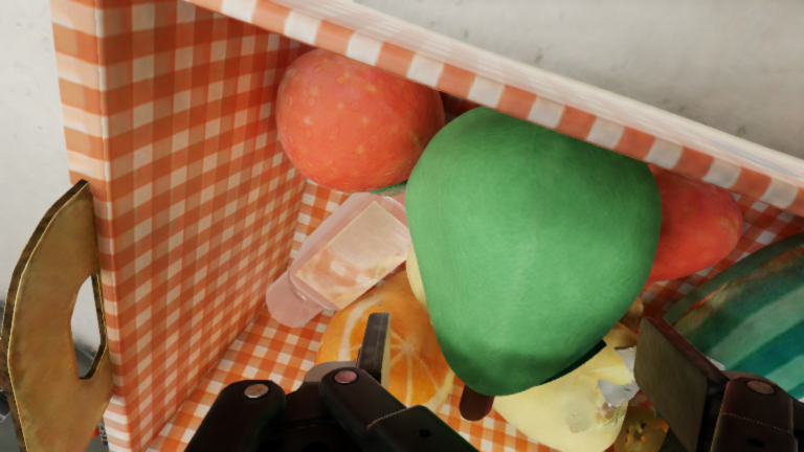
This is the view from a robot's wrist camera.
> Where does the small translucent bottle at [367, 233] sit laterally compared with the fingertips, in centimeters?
Roughly 4.7 cm to the left for the small translucent bottle at [367, 233].
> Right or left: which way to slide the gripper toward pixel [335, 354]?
left
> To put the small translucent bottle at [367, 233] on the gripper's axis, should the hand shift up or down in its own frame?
In the gripper's own frame, pointing straight at the small translucent bottle at [367, 233] requires the gripper to move up.
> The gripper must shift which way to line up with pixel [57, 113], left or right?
Hmm, left.
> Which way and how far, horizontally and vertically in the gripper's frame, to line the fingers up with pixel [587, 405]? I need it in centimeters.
The in-plane displacement from the gripper axis to pixel [587, 405] amounts to 3.7 cm to the right and 4.1 cm down.
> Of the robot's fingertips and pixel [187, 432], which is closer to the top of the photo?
The robot's fingertips are nearer the top of the photo than pixel [187, 432].
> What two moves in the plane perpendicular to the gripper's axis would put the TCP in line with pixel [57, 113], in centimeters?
To center pixel [57, 113] on the tool axis, the gripper moves 18.6 cm to the left and 6.7 cm up.
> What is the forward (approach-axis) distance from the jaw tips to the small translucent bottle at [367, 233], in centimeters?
Estimated 2.6 cm.
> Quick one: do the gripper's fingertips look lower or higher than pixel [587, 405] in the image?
In the image, the gripper's fingertips appear higher than pixel [587, 405].
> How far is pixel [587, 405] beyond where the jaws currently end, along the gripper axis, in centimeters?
It's 2.1 cm.
